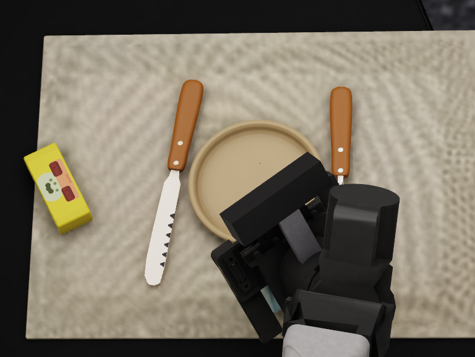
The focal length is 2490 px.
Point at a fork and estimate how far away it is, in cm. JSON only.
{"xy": [339, 104], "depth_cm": 229.9}
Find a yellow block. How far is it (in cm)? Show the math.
Position in the image: (52, 163)
Edges: (39, 150), (77, 227)
Apparent size = sqrt((77 - 39)^2 + (227 - 150)^2) = 86 px
True size: about 8.2 cm
Distance = focal length * true size / apparent size = 2490 * 8.2 / 86 = 237.4 cm
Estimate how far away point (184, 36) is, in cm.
235.1
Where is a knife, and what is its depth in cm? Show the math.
Position in the image: (178, 154)
Edges: (152, 285), (194, 79)
Apparent size = sqrt((194 - 152)^2 + (285 - 79)^2) = 210 px
True size: about 20.4 cm
Distance = focal length * true size / apparent size = 2490 * 20.4 / 210 = 241.9 cm
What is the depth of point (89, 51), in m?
2.351
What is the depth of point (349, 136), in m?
2.287
